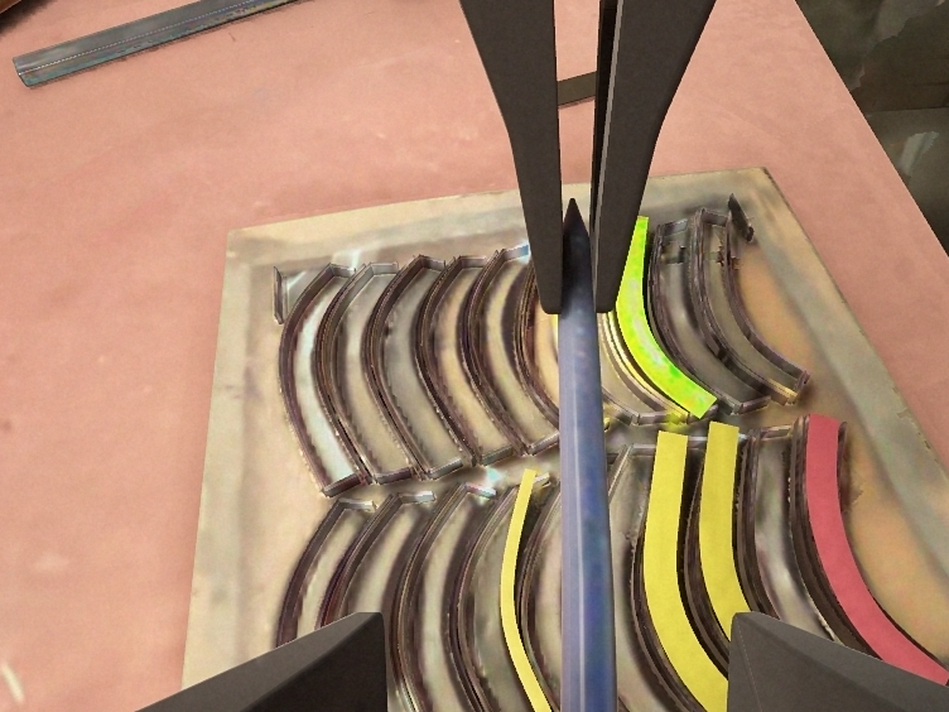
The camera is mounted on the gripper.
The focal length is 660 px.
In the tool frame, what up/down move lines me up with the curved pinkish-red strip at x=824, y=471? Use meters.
Down: 0.025 m.
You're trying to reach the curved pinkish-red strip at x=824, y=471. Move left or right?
Right.
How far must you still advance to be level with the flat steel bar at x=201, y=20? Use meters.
Approximately 0.340 m.
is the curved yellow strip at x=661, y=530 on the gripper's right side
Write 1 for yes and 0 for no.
1
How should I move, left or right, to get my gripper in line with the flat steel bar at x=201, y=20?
Left.
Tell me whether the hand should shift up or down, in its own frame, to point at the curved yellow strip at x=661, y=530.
Down.
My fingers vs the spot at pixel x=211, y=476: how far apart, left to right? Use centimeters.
Left: 10.4 cm.
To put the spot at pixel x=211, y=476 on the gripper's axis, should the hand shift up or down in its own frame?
Down.
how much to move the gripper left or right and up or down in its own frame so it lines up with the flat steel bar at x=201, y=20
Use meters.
Left: 0.194 m, up: 0.164 m.
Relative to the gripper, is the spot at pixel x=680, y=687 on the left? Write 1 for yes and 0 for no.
0
